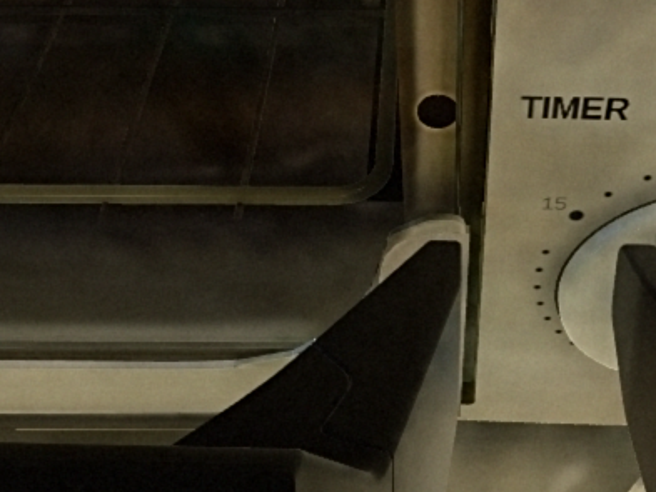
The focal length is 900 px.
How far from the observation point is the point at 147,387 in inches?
6.25

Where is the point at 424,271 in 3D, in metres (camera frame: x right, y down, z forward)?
(0.010, 0.003, 0.096)

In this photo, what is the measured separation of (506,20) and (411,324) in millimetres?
36

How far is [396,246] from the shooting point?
0.12 m

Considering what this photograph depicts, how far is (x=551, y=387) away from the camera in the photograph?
151 millimetres

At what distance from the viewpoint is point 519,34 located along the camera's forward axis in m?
0.10

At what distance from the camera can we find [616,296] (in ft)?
0.35

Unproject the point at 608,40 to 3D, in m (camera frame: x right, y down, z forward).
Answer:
(0.031, -0.023, 0.096)

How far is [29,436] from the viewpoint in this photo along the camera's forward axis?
0.640ft

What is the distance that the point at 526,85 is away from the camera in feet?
0.34

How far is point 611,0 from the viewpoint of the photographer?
9.3 cm

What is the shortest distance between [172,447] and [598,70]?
0.248 ft

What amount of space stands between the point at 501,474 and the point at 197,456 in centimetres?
14.9

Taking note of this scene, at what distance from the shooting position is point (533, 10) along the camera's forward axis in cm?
9.5

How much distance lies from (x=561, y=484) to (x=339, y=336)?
112 millimetres

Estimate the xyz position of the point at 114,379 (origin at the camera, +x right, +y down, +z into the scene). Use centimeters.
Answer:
(-3.5, 2.2, 15.7)

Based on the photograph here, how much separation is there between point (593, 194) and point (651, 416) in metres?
0.03

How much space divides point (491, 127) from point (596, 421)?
7.4 centimetres
